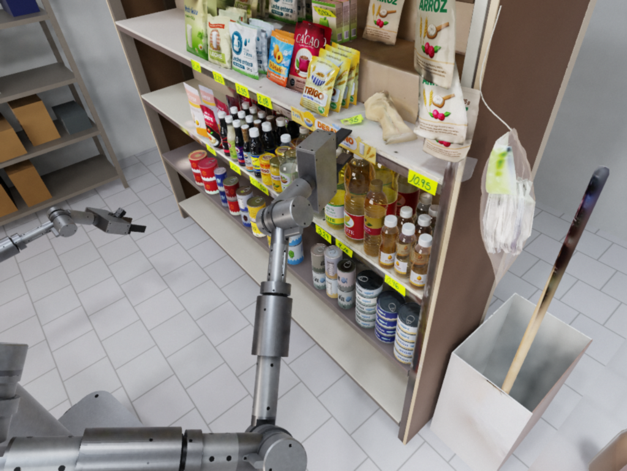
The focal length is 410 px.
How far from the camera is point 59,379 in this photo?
5.893 feet

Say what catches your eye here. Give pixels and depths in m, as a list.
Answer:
- beige cereal packet [379,25]: 1.015 m
- peach tea packet [278,47]: 1.131 m
- white milk powder bag [240,40]: 1.188 m

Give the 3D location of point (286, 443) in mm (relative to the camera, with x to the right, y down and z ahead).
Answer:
(-35, 266, 525)

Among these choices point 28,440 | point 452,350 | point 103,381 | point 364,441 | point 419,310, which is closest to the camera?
point 28,440

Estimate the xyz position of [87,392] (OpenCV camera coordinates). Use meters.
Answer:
(-0.961, 0.666, 1.742)

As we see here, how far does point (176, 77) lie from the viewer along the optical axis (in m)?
2.162

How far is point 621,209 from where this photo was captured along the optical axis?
2164 millimetres

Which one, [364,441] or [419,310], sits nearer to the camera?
[419,310]

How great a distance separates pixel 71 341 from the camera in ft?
6.380

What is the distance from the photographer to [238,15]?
125.0 cm

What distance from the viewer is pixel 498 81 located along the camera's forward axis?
0.650 metres

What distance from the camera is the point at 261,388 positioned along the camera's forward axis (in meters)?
0.626

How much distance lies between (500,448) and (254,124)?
128.3 centimetres

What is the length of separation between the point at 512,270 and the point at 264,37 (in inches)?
66.00

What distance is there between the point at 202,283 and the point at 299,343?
65.9 cm

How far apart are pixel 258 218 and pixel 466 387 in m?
0.898

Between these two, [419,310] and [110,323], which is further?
[110,323]

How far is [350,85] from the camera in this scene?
0.987 meters
